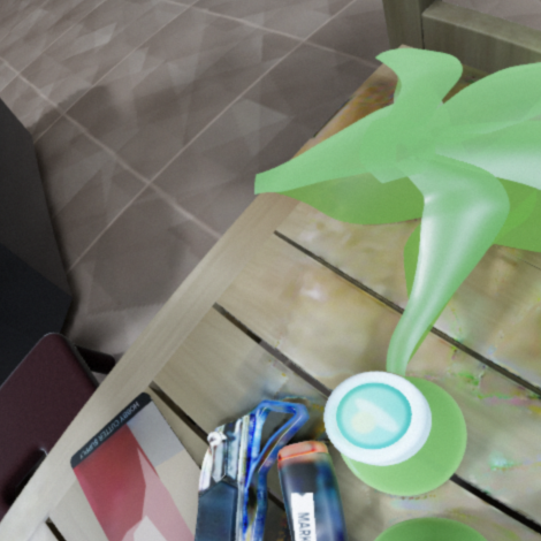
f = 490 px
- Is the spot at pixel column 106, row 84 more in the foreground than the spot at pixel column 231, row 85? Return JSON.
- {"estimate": false}
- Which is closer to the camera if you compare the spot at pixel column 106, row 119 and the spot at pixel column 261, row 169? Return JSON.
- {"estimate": "spot at pixel column 261, row 169"}
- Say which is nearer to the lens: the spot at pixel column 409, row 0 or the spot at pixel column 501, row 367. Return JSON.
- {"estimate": "spot at pixel column 501, row 367"}
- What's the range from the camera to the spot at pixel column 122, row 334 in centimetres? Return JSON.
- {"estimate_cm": 70.2}
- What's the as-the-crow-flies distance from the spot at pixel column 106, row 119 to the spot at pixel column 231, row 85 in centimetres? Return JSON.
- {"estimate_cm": 29.1}
